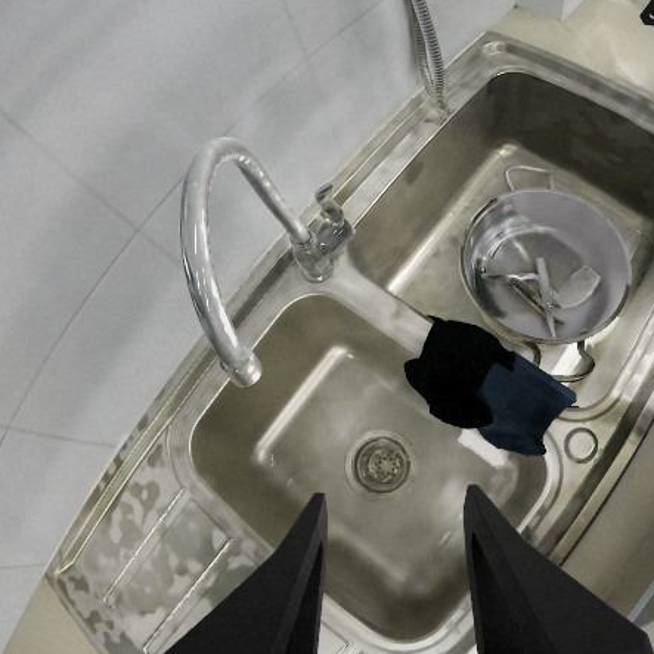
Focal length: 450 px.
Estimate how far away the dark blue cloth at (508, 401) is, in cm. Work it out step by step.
True size ~ 8.4 cm
Edge pixels: (482, 383), (547, 428)
Apparent size = sqrt((547 - 482)**2 + (428 - 383)**2) = 79 px
Depth = focal length * true size / apparent size = 450 * 8.4 / 79 = 47.8 cm
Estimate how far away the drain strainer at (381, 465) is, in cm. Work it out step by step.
True size ~ 8.9 cm
Edge pixels: (381, 436), (381, 494)
Apparent size = 494 - 436 = 58 px
Depth = focal length * true size / apparent size = 450 * 8.9 / 58 = 69.1 cm
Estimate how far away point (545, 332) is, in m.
0.673
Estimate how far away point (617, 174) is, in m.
0.666
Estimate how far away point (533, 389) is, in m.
0.447
